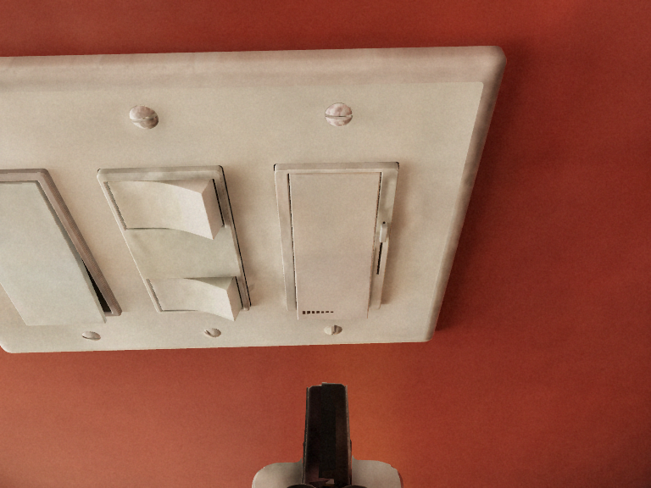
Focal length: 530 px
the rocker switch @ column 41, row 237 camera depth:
15.3 cm
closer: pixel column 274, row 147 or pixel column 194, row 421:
Pixel column 274, row 147
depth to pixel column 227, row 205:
14.7 cm
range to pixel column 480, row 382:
24.9 cm
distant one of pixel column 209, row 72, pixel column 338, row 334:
Pixel column 338, row 334
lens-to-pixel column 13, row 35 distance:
11.8 cm
